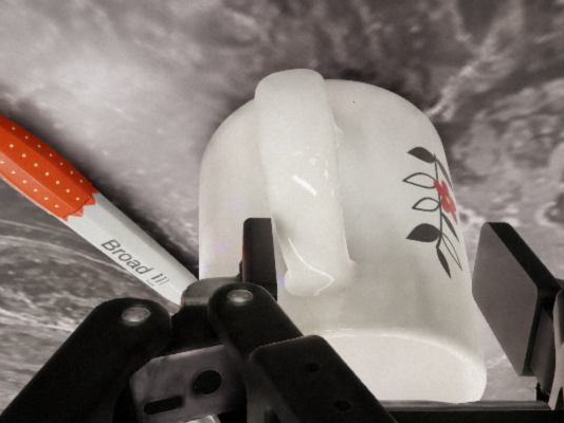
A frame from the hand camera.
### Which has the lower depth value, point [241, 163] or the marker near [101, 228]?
Point [241, 163]

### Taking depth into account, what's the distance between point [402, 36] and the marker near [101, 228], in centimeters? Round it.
Approximately 14cm

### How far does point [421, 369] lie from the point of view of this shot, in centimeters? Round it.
Approximately 25cm

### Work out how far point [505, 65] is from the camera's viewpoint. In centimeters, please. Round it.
Approximately 24cm

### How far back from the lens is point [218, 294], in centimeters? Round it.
Approximately 12cm

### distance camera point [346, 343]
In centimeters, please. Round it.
Approximately 27cm

